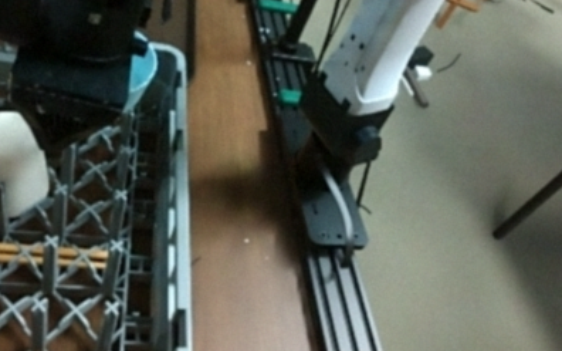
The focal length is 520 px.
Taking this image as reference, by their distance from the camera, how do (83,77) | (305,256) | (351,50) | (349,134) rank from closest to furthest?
(83,77), (351,50), (349,134), (305,256)

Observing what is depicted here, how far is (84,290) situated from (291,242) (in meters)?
0.236

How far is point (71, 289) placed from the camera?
0.474 m

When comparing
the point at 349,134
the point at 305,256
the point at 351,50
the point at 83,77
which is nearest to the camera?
the point at 83,77

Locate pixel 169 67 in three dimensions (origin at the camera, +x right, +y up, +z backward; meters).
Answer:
(-0.136, 0.131, -0.610)

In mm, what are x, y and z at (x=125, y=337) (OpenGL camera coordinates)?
(-144, -147, -482)

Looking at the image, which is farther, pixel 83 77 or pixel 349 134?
pixel 349 134

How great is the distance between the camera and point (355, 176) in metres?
1.820

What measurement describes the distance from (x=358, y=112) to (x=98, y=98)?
0.918 ft

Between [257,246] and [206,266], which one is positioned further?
[257,246]

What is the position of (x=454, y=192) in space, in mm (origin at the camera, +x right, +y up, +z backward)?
(604, -51, -1936)

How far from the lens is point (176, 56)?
23.30 inches

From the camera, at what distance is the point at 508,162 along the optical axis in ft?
7.054

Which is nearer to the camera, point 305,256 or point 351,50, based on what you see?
point 351,50

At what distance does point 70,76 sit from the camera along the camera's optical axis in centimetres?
28.1

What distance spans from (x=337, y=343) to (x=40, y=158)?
13.25 inches

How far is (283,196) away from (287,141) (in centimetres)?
6.9

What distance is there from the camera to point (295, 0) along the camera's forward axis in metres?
2.439

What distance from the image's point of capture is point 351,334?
1.805 feet

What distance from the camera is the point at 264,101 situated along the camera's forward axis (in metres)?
0.747

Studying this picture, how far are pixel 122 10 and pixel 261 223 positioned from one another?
378 millimetres

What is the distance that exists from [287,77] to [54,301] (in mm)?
457

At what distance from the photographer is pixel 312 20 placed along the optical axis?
237.2 cm
